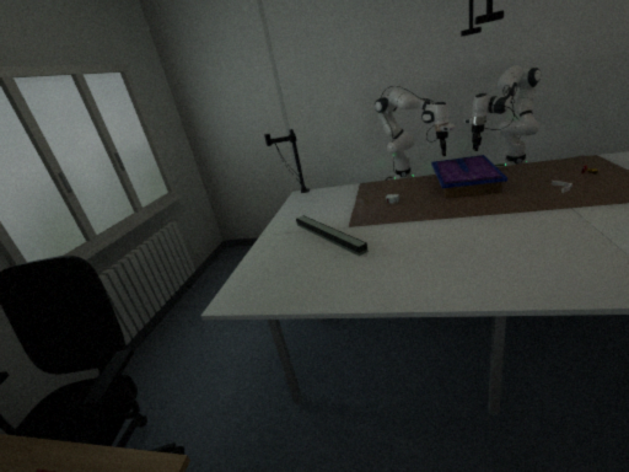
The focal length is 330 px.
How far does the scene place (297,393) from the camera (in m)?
1.80

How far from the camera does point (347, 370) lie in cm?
197.8

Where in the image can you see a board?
(492,188)

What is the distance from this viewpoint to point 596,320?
195.7 cm

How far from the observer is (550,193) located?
186.3cm

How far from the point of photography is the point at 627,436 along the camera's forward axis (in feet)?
4.57

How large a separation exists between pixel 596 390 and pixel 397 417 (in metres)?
0.95

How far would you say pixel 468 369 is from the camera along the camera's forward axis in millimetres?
1827

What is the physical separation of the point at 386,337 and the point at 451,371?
0.44 m

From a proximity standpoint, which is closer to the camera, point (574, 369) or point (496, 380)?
point (496, 380)

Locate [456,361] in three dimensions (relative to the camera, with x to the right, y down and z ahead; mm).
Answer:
(805, 715, 1885)

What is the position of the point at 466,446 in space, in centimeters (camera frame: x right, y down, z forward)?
(67.6, 93.9, 148.0)

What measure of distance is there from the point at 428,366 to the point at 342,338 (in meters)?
0.57

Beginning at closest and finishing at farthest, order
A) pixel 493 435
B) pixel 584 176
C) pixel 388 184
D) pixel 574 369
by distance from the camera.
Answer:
pixel 493 435
pixel 574 369
pixel 584 176
pixel 388 184

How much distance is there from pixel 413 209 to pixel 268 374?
1356mm

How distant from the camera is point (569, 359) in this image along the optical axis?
1763mm

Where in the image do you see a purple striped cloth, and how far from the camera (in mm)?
(477, 172), 2086 mm

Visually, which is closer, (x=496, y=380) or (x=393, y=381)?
(x=496, y=380)

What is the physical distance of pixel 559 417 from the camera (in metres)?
1.51
